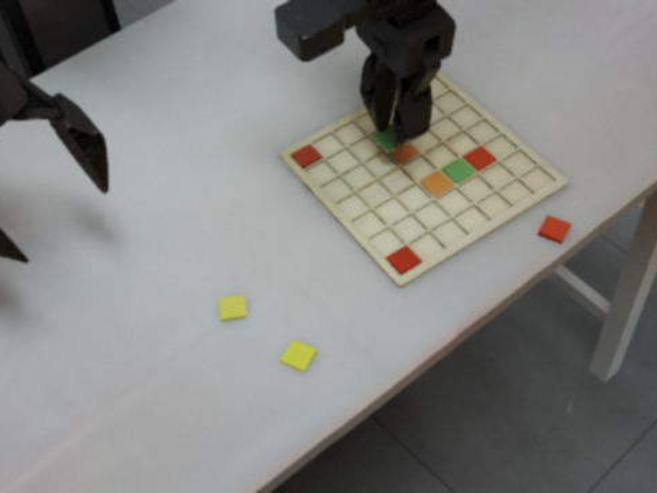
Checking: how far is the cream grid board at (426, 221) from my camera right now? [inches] 36.9 inches.
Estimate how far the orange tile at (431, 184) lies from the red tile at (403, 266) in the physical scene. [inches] 4.3 inches.
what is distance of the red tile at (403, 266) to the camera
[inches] 35.5 inches.
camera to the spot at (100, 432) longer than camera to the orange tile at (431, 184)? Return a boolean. False
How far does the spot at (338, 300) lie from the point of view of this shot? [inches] 35.0 inches.
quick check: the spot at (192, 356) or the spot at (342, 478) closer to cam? The spot at (192, 356).
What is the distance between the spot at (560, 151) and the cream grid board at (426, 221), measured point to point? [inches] 6.8 inches.
